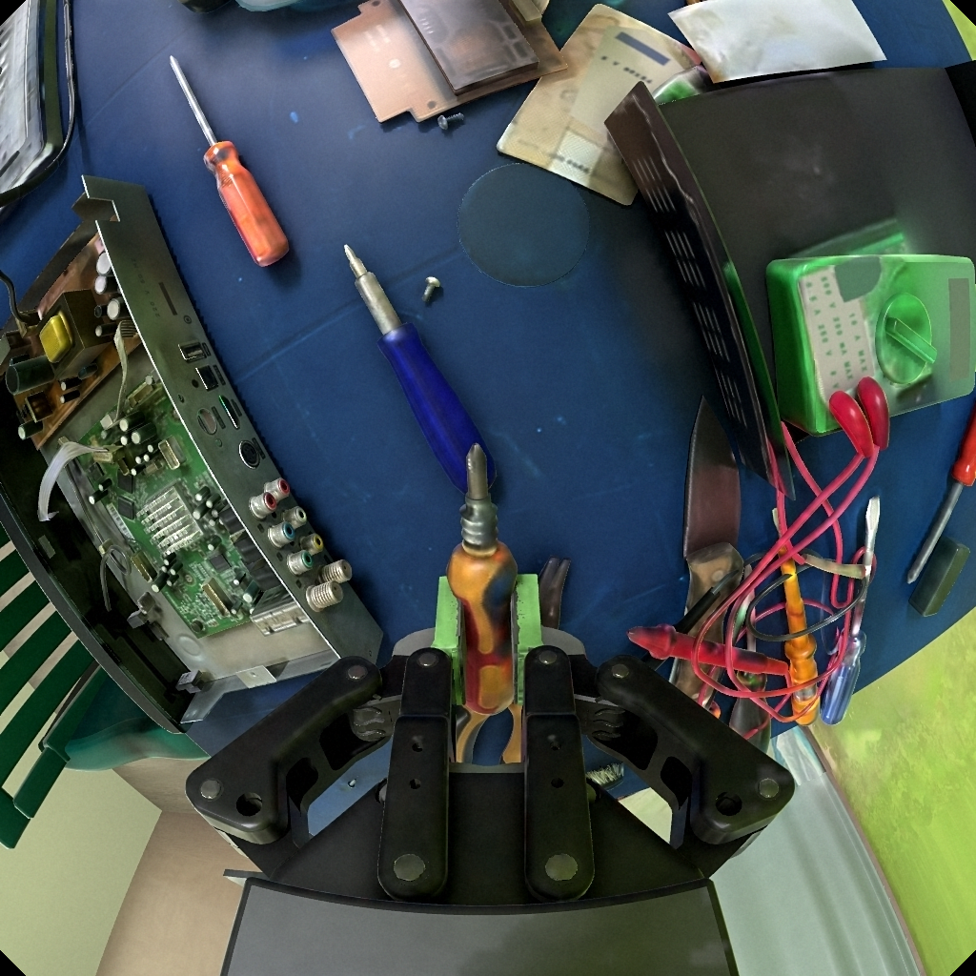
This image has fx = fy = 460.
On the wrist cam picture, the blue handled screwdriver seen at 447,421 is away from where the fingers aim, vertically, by 5.4 centimeters up.
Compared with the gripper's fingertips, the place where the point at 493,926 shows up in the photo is lower.
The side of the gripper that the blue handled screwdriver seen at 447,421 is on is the left.
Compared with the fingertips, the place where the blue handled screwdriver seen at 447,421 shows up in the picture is higher.
